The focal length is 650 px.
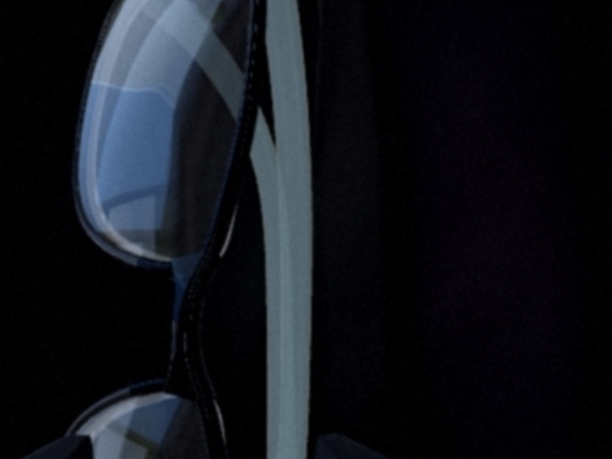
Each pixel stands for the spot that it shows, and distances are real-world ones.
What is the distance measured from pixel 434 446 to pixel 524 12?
6.7 centimetres

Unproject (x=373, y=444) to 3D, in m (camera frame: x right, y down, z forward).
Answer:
(0.010, 0.028, 0.083)

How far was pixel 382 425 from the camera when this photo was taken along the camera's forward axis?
8.4 centimetres

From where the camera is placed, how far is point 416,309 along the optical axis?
0.093 meters

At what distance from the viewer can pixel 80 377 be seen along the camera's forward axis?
0.097 meters

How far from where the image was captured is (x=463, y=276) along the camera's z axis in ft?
0.307

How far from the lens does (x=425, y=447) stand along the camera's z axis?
0.294 ft

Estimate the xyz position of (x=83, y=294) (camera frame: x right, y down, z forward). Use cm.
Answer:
(-3.5, 1.0, 10.0)

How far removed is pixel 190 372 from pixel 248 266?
0.032 meters

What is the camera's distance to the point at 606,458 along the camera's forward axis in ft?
0.260

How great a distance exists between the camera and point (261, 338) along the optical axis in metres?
0.101

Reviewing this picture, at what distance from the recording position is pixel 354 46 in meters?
0.099

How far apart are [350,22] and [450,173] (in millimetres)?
28

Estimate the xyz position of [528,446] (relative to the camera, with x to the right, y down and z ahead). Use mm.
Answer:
(32, 30, 85)

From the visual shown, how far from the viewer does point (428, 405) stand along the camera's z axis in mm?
91
